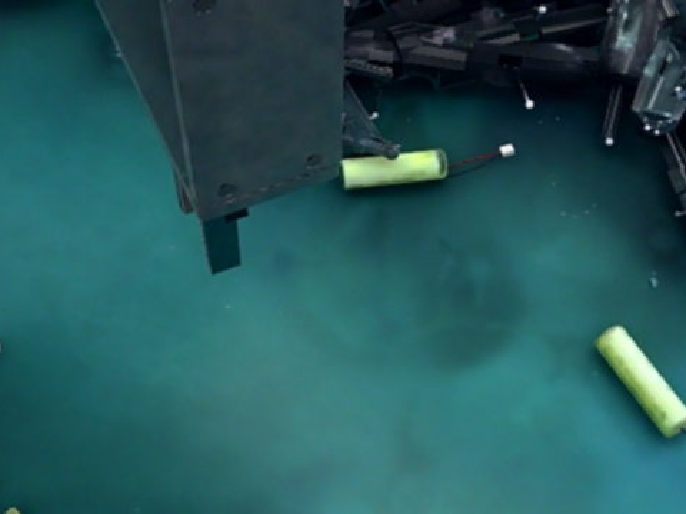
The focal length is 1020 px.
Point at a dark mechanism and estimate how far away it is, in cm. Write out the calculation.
Pixel: (556, 27)
Opposite edges: (475, 31), (605, 25)
Size in the image = sqrt((605 - 475)^2 + (31 - 25)^2) = 130 px
True size ≈ 6.8 cm
Depth = focal length * true size / size in the image = 1020 * 6.8 / 130 = 53.4 cm
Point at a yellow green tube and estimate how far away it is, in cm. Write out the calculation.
Pixel: (646, 387)
Opposite edges: (604, 331), (684, 433)
Size in the image = sqrt((684 - 604)^2 + (433 - 331)^2) = 130 px
True size ≈ 5.4 cm
Depth = focal length * true size / size in the image = 1020 * 5.4 / 130 = 42.4 cm
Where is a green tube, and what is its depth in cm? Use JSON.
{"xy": [386, 174], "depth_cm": 49.9}
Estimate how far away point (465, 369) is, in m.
0.457
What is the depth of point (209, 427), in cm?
43.7
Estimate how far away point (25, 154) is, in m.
0.511
